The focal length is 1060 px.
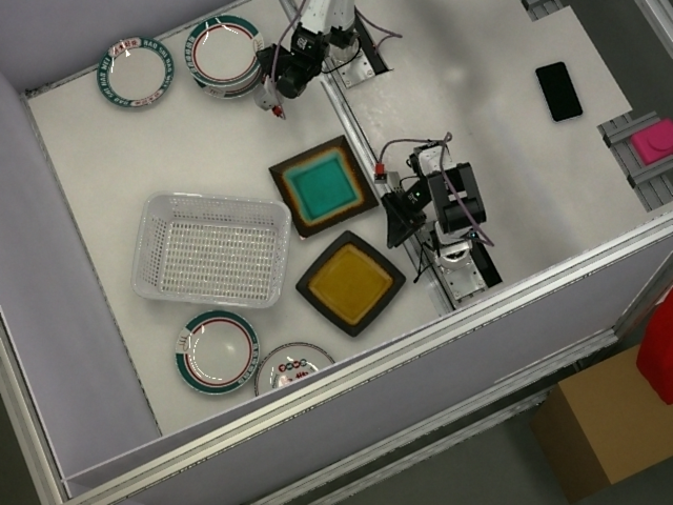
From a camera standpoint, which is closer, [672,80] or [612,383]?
[612,383]

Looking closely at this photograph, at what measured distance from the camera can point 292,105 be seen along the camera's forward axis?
8.772 feet

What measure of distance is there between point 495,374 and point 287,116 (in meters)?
0.84

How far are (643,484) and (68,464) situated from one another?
198.9 centimetres

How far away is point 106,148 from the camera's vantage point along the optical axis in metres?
2.68

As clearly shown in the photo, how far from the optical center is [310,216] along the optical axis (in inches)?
101.39

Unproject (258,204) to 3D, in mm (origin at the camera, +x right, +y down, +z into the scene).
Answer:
(-185, -113, 2497)

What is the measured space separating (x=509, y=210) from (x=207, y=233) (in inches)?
28.92

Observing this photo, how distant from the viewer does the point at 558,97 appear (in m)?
2.61

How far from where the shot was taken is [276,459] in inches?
83.68

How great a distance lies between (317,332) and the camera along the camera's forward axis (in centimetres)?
249.6

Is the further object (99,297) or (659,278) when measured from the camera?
(99,297)

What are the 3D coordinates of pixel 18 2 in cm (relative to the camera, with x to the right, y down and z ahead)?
(-73.7, -57.8, 244.8)

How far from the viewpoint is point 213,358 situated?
2.49m

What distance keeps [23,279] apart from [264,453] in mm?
556

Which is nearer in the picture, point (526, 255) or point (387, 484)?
point (526, 255)

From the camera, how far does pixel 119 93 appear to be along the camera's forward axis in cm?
271.2

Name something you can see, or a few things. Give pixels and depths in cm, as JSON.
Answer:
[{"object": "yellow brown square plate", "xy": [348, 273], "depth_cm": 252.7}, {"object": "white plastic basket", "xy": [151, 293], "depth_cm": 250.1}, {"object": "white round plate", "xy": [219, 346], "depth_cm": 249.8}, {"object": "phone", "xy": [563, 108], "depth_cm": 260.2}, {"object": "green square plate", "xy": [324, 198], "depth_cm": 258.6}]
